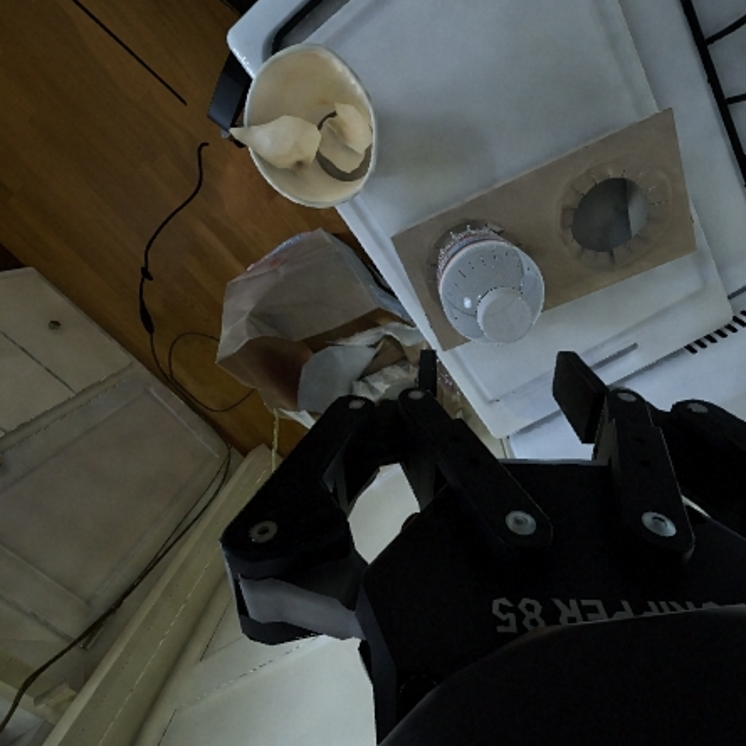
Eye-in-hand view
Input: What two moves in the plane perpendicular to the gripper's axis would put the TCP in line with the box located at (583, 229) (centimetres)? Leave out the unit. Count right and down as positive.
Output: [12.1, -3.7]
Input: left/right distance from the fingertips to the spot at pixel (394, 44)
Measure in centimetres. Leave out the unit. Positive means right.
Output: -5.8
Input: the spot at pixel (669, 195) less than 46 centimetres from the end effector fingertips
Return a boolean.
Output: True
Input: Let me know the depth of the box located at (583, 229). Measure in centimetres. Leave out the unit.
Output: 36.5
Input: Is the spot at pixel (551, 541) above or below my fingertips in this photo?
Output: Below
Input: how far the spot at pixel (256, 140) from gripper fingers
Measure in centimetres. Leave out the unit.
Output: 21.0
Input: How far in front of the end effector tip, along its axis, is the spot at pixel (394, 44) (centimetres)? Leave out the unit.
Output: 23.3
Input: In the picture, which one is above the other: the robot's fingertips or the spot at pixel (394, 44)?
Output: The spot at pixel (394, 44)
